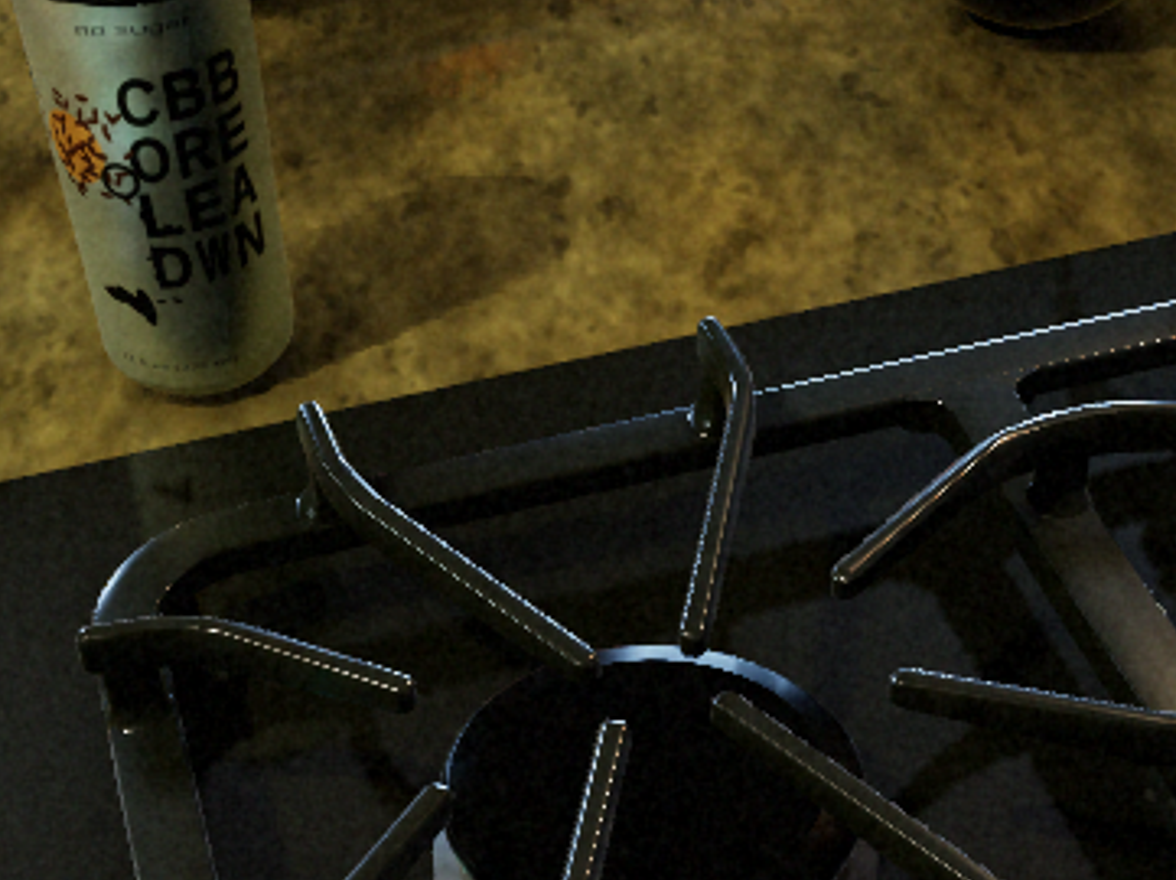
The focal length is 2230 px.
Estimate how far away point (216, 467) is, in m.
0.60
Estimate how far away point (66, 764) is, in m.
0.53
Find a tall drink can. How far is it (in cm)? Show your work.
Location: (177, 105)
Edges: (59, 181), (269, 145)
Size in pixels = sqrt((269 - 59)^2 + (181 - 145)^2) = 213 px
Actual size: about 5.5 cm
Distance from the camera = focal length * actual size / size in pixels = 2230 * 5.5 / 213 = 57.6 cm
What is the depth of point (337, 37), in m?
0.76
